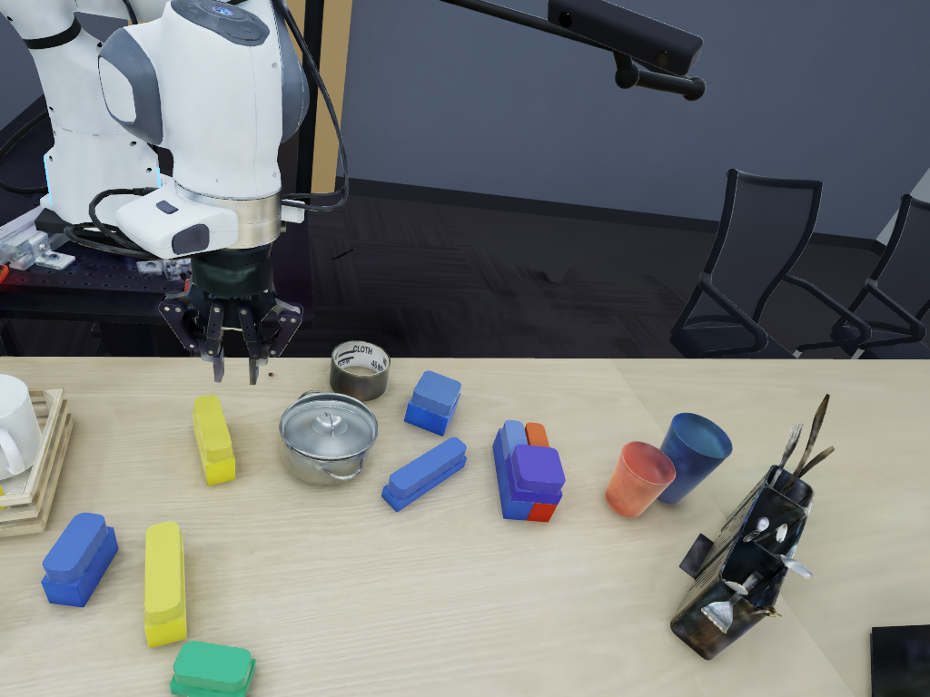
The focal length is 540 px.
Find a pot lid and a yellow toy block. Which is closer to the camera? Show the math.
Pot lid: at (313, 428), depth ≈ 67.2 cm
Yellow toy block: at (170, 566), depth ≈ 50.4 cm
Depths: 50.4 < 67.2
Closer to the camera: yellow toy block
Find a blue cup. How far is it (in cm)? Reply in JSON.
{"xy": [688, 456], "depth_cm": 72.4}
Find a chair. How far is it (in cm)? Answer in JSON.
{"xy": [737, 275], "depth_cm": 192.6}
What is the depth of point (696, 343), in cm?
184.4
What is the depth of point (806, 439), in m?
1.006
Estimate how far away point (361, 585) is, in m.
0.592
